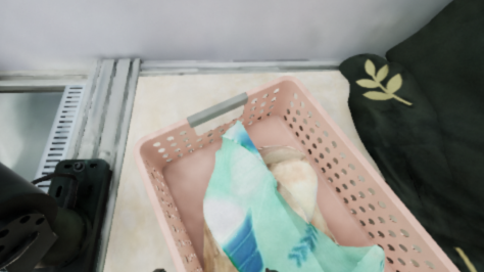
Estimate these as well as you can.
How far left/right, up/down and in/out from the fingertips is the point at (x=92, y=52)? Answer in a sentence. -> Seen from the gripper's frame, the fingertips reach the point at (x=92, y=52) by moving 239 mm left, 60 mm up and 367 mm forward.
how much to nudge the hand left or right for the pink basket at (x=190, y=176)
Answer in a sentence. -> I need to move sideways to line up with the pink basket at (x=190, y=176), and the move is 42 mm left.
